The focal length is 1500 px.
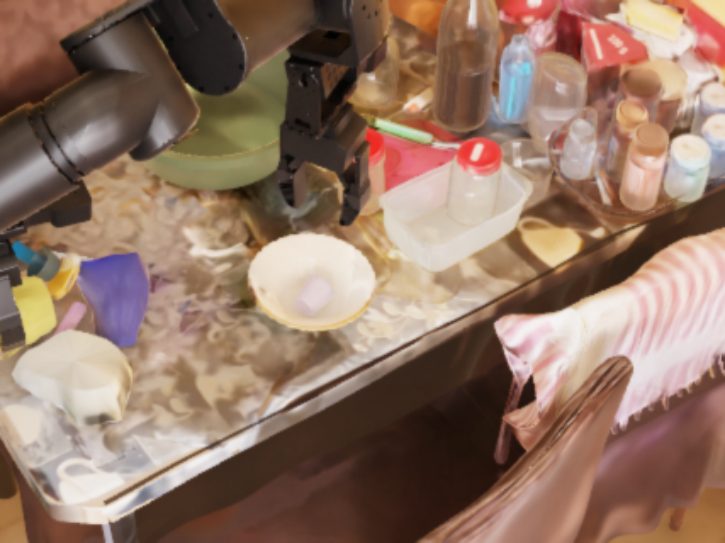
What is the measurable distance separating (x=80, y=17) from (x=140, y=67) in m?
0.852

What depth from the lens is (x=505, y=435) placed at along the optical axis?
77.61 inches

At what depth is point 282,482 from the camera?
6.605ft

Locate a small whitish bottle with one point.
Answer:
(583,145)

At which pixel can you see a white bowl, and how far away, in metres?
(313, 255), 1.870 metres

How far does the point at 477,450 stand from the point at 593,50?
572 mm

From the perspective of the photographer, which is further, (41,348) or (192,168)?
(192,168)

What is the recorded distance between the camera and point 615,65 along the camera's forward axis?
203.8cm

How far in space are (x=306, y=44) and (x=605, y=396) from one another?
0.502 meters

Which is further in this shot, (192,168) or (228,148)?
(228,148)

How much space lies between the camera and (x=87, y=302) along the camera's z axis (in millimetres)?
1830

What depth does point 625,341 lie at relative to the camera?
5.874ft

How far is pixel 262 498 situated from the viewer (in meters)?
1.997

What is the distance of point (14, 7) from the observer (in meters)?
2.037

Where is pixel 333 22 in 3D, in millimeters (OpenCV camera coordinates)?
(-28, -245, 1475)

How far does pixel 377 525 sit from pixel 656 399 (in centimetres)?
40.0

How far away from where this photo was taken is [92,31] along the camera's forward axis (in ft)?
4.220

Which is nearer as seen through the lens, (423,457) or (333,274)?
(333,274)

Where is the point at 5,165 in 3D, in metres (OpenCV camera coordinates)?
(-0.301, -0.089, 1.264)

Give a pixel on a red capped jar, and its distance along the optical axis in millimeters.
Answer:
(469, 201), 1908 millimeters
